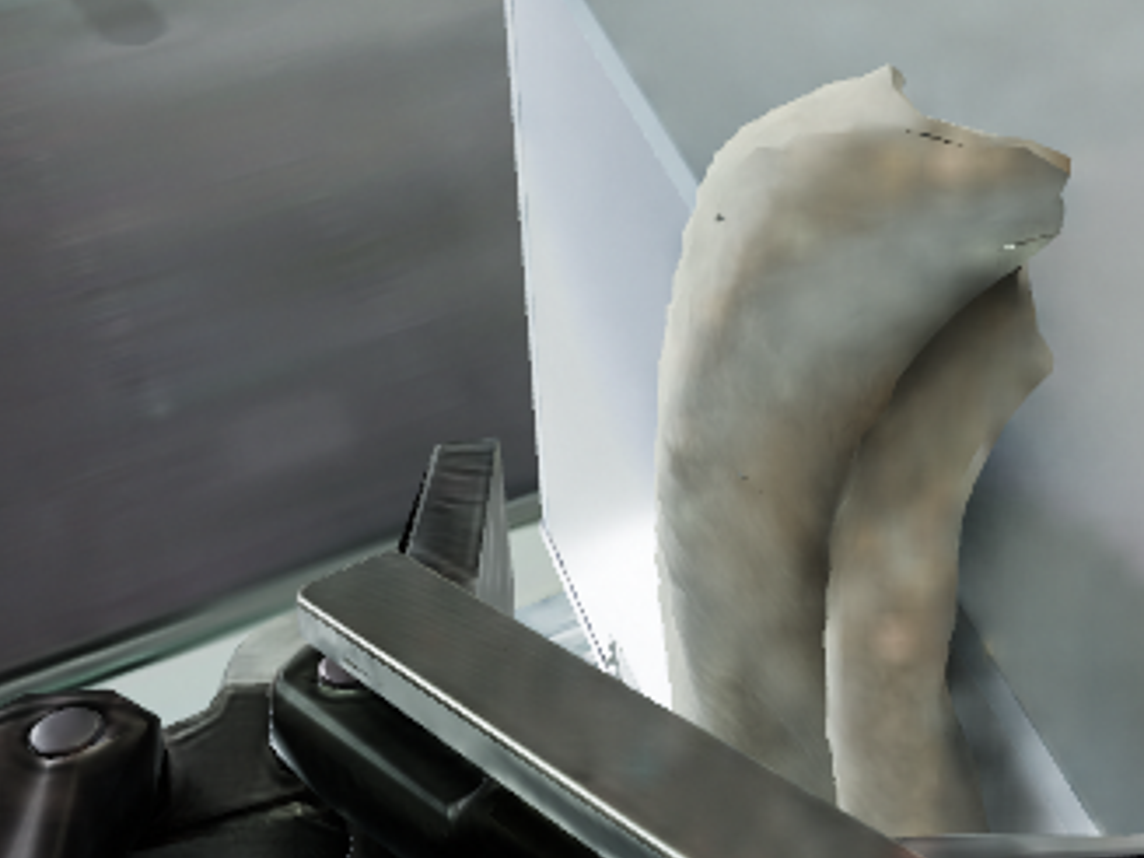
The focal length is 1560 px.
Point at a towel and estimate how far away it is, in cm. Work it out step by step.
Position in the image: (837, 555)
Opposite edges: (658, 419), (982, 464)
Size in the image = √((982 − 658)² + (464 − 419)²) = 327 px
Actual size ≈ 4.2 cm
Depth = focal length × actual size ÷ size in the image = 1560 × 4.2 ÷ 327 = 20.0 cm
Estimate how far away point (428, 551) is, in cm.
13.0
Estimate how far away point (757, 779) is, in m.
0.078
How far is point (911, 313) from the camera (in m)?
0.194
